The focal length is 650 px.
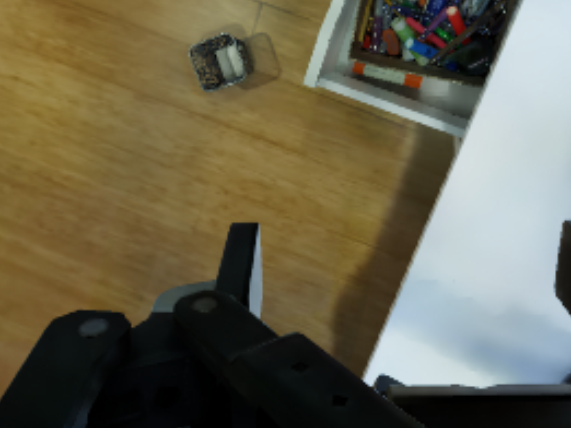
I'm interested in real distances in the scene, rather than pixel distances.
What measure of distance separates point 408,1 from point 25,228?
1.136m

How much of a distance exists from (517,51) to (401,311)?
273 millimetres

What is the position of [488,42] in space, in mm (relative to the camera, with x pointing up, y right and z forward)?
(235, 278, 850)

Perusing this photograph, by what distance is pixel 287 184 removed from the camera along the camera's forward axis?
141.5 cm

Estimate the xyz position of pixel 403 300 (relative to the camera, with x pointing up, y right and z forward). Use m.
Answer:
(-0.085, 0.118, 0.640)

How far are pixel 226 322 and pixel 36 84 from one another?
1.522m

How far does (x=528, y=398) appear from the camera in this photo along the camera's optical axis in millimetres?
96

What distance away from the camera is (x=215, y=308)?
0.384 ft

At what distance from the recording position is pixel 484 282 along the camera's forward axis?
0.614 m

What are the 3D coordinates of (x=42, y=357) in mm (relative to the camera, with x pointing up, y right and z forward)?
(-22, -38, 105)

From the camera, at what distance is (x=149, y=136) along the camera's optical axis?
4.800 ft

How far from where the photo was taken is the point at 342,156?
1.366 m

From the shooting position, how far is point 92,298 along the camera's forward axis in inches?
63.95

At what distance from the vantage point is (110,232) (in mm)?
1560

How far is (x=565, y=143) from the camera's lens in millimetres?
558
